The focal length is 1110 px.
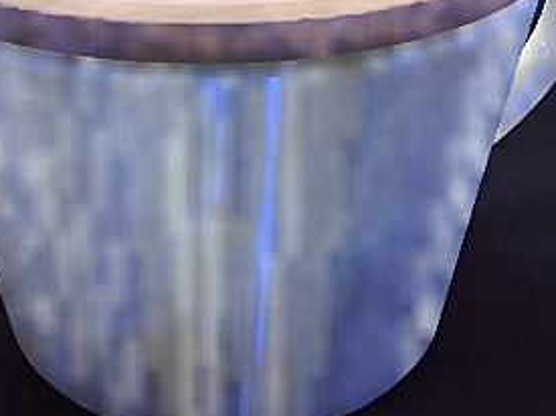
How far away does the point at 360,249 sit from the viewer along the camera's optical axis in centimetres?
15.6

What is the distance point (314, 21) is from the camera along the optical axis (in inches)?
5.05

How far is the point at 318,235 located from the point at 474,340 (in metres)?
0.06

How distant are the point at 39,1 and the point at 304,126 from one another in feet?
0.12

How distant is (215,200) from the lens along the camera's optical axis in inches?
5.66

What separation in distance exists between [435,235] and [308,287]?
0.02m

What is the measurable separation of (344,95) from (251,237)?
2.4cm

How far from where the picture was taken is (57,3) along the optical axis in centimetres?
13.0

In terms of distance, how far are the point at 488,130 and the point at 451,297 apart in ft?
0.18

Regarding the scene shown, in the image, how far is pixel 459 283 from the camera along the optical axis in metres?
0.22

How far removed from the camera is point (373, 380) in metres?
0.18

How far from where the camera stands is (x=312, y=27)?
5.06 inches

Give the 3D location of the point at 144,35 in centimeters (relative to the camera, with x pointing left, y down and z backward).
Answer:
(1.5, -2.0, -12.7)

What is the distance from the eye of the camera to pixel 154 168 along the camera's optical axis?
5.54 inches

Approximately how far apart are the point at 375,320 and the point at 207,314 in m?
0.03

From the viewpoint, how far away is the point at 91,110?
13.7 centimetres

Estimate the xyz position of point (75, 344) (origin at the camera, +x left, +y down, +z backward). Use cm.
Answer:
(3.1, 2.1, -17.0)

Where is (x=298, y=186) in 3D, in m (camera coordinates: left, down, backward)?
(-0.003, -0.003, -0.144)
